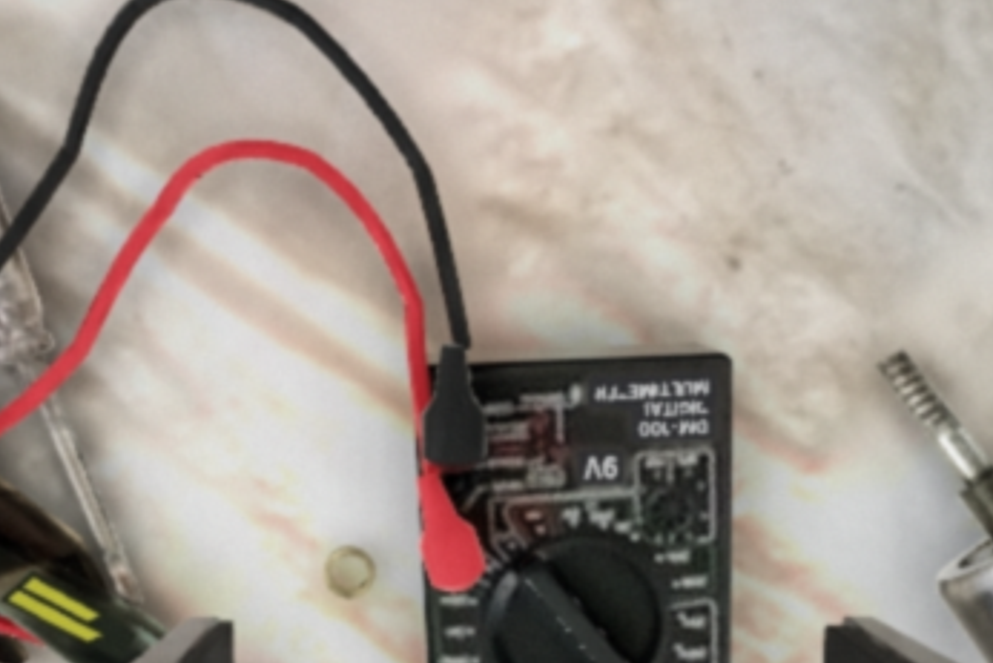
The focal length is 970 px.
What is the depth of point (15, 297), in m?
0.21
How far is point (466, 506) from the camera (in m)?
0.21
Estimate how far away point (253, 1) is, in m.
0.18
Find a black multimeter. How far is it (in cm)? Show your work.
Pixel: (526, 578)
Edges: (424, 607), (731, 607)
Size in pixels = 731 − 424 = 307 px
Real size ≈ 6.8 cm
Depth = focal length × real size / size in pixels = 970 × 6.8 / 307 = 21.5 cm
